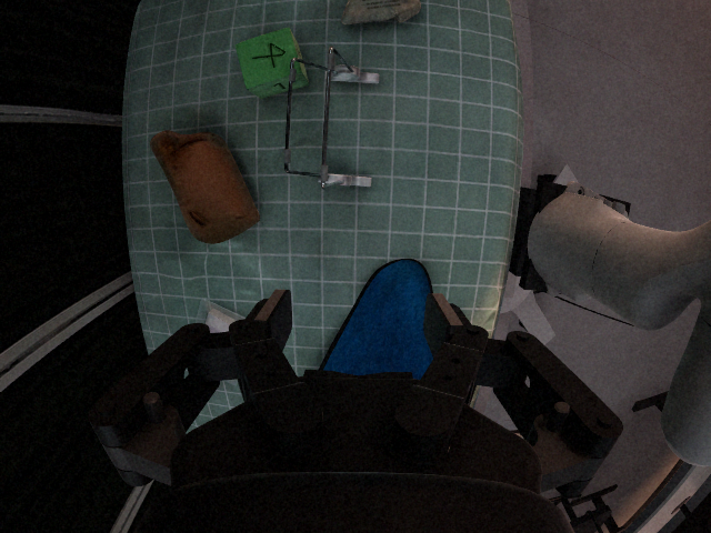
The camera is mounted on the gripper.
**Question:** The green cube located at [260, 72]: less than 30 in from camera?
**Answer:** yep

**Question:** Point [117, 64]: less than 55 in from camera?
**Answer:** yep

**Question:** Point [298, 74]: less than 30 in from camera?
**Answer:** yep

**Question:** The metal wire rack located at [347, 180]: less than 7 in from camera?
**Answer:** nope

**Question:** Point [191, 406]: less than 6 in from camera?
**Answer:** yep

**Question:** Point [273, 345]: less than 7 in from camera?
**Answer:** yep

